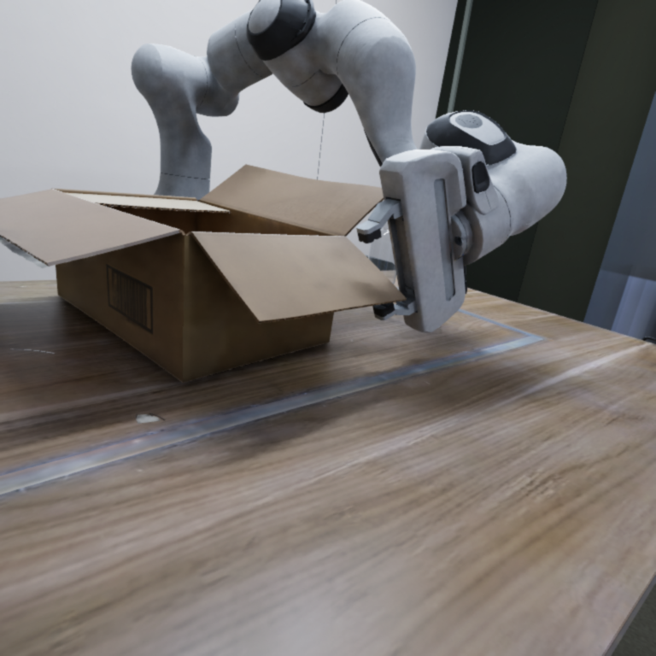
Seen from the camera, the brown cardboard box located at column 266, row 232 lies at a depth of 24 inches.
Between the spot at column 289, row 448 and the spot at column 200, row 132, the greater distance from the camera belongs to the spot at column 200, row 132.
The z-distance from the camera to the spot at column 636, row 280 is 70 inches.
The depth at the spot at column 444, row 149 is 19 inches.
In camera coordinates, the spot at column 74, row 500 has a depth of 10 inches.
In this image, the depth of the spot at column 589, row 255 is roughly 75 inches.
The range from the camera to the spot at column 560, row 373 is 23 inches.
